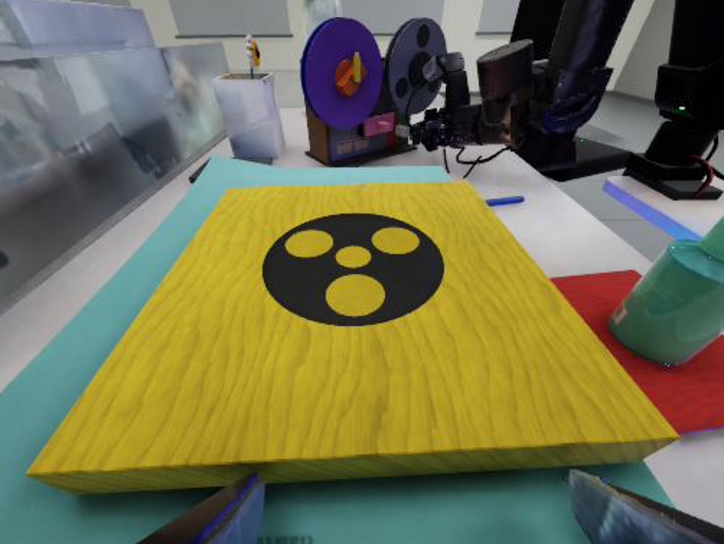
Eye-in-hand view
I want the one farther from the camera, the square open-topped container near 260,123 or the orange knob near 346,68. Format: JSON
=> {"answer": "square open-topped container"}
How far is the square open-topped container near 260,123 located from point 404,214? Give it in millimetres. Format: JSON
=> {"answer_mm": 457}
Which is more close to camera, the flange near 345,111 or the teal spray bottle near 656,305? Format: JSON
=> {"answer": "teal spray bottle"}
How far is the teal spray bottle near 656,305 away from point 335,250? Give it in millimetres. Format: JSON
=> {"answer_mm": 205}
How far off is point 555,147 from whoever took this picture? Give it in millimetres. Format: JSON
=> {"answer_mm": 943}
